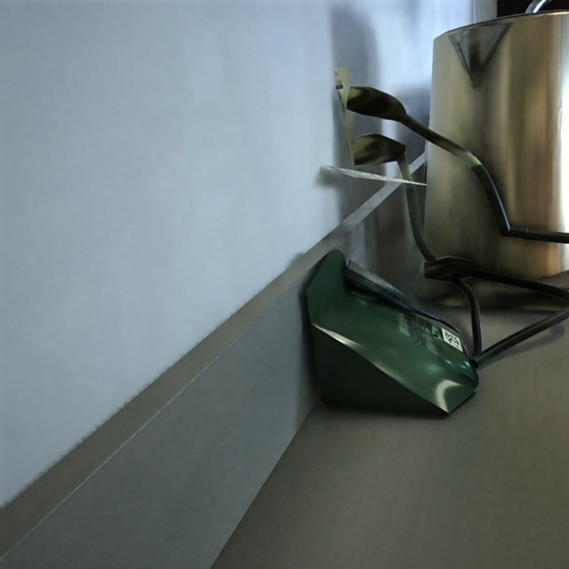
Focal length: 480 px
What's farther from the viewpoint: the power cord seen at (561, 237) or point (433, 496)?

The power cord seen at (561, 237).

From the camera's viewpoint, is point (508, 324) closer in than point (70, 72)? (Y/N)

N.

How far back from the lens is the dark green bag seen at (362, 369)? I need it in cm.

33.3 centimeters.

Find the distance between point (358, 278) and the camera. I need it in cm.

38.7 centimeters.

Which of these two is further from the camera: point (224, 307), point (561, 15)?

Point (561, 15).

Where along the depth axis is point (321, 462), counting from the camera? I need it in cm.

30.3 centimeters.

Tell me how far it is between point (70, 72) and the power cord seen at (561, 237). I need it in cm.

40.1 centimeters.

